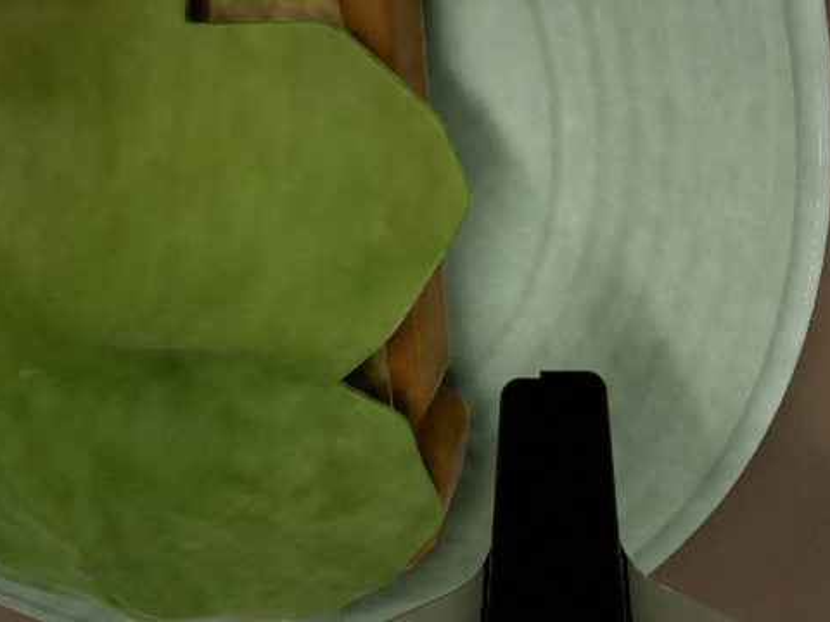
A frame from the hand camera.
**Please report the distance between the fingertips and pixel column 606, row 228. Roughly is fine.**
4 cm

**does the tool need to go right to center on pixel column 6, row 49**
no

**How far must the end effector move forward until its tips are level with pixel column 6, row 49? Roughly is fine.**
3 cm

